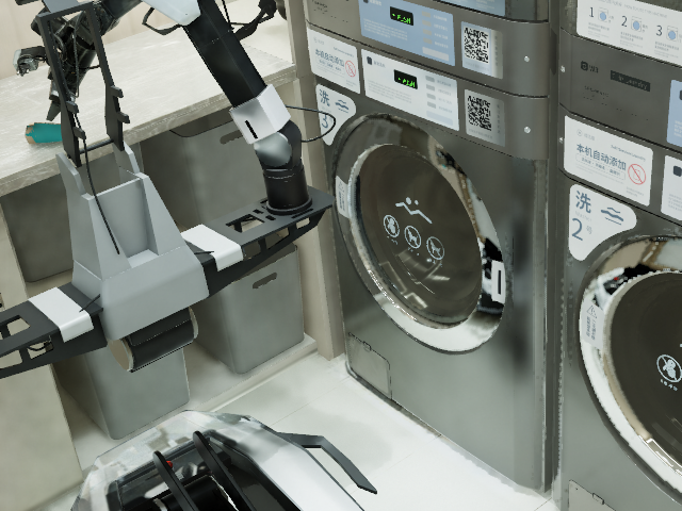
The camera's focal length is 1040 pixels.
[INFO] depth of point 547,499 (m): 2.34
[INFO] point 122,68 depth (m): 2.47
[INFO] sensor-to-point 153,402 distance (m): 2.59
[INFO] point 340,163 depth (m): 2.38
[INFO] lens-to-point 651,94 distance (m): 1.59
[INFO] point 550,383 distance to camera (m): 2.17
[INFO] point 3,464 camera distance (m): 2.33
